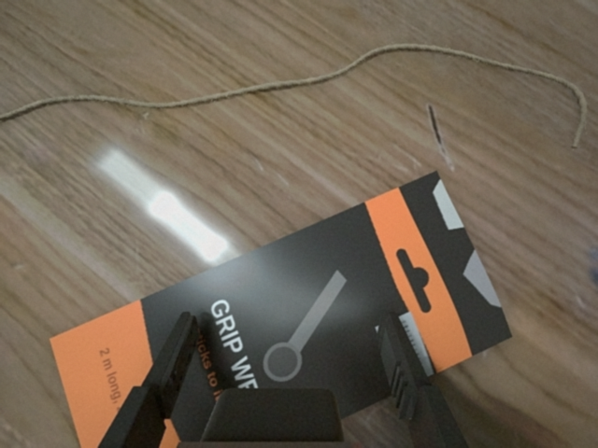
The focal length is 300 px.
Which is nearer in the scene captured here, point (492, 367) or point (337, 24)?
point (492, 367)

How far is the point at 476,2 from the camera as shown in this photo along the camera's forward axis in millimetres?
170

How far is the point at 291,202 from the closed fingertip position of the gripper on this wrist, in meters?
0.061

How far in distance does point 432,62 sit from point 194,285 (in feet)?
0.573

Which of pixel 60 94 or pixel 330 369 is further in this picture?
pixel 60 94

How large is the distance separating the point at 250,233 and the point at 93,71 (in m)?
0.126

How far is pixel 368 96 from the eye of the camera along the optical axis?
6.40 inches

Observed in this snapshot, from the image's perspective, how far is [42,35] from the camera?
16.7 centimetres

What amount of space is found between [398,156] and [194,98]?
4.46 inches

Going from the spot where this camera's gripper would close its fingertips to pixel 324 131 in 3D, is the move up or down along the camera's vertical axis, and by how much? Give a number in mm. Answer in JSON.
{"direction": "up", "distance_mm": 97}

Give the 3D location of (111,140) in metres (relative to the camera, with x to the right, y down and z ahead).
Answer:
(-0.100, -0.045, 0.159)

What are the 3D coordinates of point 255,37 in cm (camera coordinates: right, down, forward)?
(-2.4, -10.5, 16.7)

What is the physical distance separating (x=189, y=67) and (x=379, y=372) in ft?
0.613

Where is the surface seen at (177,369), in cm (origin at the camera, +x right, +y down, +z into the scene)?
(-4.6, 5.5, 11.3)

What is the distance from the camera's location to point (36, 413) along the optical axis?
14.2 cm

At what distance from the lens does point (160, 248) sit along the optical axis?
0.498 ft

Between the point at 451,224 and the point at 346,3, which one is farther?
the point at 346,3

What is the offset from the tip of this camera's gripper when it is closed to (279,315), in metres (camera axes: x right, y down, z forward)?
(-0.005, -0.002, 0.008)

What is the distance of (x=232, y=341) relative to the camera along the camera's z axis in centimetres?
14.3

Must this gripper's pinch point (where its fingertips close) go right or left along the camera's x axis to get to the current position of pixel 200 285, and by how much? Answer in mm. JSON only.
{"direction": "left", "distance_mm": 44}

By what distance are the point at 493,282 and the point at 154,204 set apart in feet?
0.583

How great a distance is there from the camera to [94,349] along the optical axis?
5.64 inches

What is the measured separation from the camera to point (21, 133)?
0.160 metres

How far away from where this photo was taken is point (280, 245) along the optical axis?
150mm

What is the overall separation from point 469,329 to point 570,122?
0.125 m
